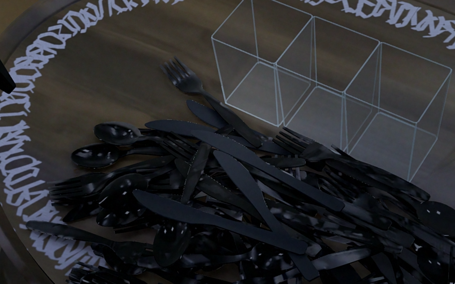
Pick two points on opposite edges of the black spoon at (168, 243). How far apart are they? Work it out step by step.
True size ≈ 3.2 cm
Edges: (154, 238), (186, 249)
Size in pixels = √((186 − 154)² + (249 − 238)²) = 34 px
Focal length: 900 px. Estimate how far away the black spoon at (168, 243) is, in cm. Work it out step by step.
Distance from the camera = focal length × true size ÷ size in pixels = 900 × 3.2 ÷ 34 = 84.7 cm
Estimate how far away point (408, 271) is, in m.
0.82
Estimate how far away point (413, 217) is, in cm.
84.1
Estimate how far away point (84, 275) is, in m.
0.85
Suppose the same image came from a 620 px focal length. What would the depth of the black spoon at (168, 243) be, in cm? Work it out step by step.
Distance from the camera = focal length × true size ÷ size in pixels = 620 × 3.2 ÷ 34 = 58.4 cm
